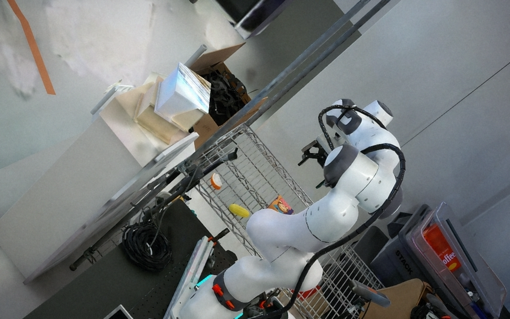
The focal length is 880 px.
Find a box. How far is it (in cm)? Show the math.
Pixel: (175, 99)
Edges: (167, 121), (199, 75)
Span in the image = sqrt((199 - 167)**2 + (121 - 75)**2) = 56 px
Real span ~ 18.8 cm
Depth = focal length * real span / span in the image = 880 * 18.8 / 56 = 295.4 cm
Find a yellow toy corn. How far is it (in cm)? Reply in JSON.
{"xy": [233, 207], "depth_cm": 309.1}
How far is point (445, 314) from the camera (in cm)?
317.7
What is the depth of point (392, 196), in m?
2.09
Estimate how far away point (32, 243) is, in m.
3.21
